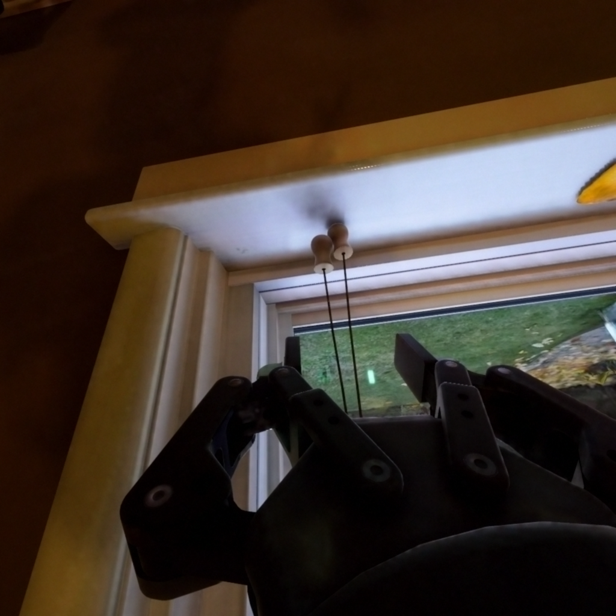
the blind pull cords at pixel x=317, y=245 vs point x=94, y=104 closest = the blind pull cords at pixel x=317, y=245
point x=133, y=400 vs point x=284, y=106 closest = point x=133, y=400
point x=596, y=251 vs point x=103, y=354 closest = point x=103, y=354
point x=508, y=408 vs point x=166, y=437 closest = point x=508, y=408
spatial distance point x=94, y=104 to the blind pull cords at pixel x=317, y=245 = 433 millimetres
